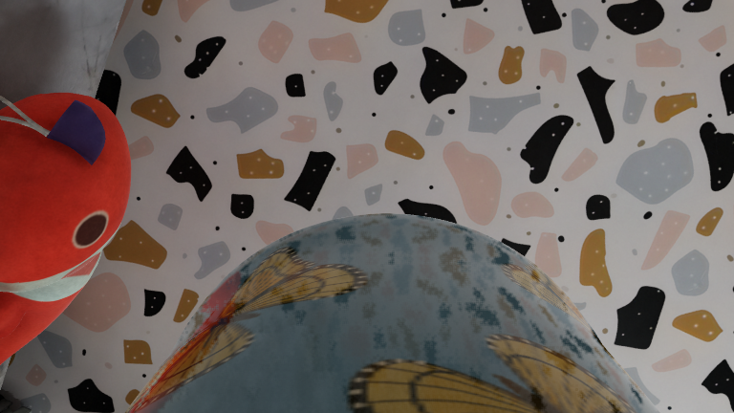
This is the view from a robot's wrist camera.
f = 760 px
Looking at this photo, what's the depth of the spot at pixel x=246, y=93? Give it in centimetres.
Around 64.6 cm.
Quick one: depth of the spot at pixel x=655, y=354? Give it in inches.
Around 26.2 in.
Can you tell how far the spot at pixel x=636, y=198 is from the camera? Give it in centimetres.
Around 64.1 cm.
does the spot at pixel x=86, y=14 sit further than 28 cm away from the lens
Yes.
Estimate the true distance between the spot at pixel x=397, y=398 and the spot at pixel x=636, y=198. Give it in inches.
Around 24.3 in.
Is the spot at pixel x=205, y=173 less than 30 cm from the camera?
No.
